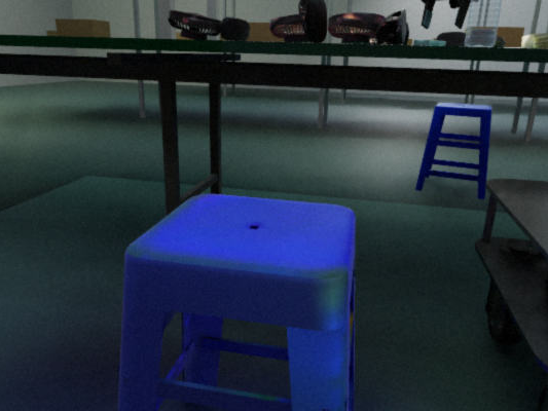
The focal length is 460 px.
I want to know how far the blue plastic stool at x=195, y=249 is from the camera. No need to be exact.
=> About 0.59m.
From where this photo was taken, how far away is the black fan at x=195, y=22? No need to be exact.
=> About 1.21m.
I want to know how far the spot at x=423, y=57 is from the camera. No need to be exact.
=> About 1.05m.
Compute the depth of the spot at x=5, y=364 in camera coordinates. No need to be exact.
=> About 1.08m.
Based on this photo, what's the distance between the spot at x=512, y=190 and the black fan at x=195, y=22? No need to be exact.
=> About 0.89m.
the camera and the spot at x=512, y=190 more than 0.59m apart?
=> Yes.
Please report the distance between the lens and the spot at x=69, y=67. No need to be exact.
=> About 1.63m.
